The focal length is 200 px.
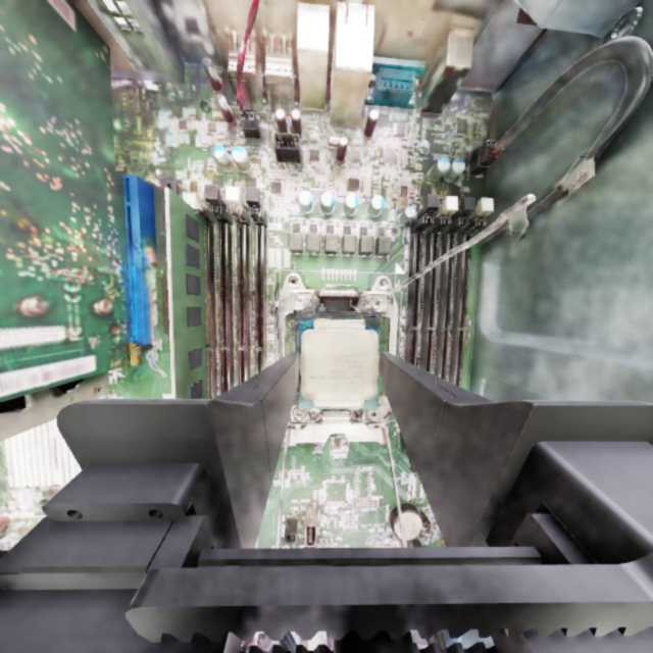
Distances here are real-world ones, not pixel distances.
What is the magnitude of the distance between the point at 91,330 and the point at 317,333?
0.104m

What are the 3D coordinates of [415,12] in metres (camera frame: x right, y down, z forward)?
(0.040, -0.140, 0.089)

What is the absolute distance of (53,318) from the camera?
0.078 meters

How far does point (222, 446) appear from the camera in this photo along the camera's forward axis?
0.135 ft

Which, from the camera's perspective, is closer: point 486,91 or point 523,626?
point 523,626

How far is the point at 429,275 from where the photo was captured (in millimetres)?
123

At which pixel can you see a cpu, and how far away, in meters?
(342,359), 0.110 meters

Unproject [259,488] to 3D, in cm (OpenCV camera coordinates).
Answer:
(-2.0, 4.9, 6.1)

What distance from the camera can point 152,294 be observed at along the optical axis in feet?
0.378

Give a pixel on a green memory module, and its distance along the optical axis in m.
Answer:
(190, 304), 0.100 m

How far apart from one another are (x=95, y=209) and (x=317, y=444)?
170mm

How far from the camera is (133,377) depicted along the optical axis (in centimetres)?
12.3

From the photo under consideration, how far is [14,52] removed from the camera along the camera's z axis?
0.219ft

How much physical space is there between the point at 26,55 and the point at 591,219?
218mm

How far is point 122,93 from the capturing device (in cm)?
10.9

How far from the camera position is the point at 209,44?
103 millimetres

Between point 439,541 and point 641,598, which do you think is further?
point 439,541

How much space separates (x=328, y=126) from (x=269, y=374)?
143mm

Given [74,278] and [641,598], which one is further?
[74,278]
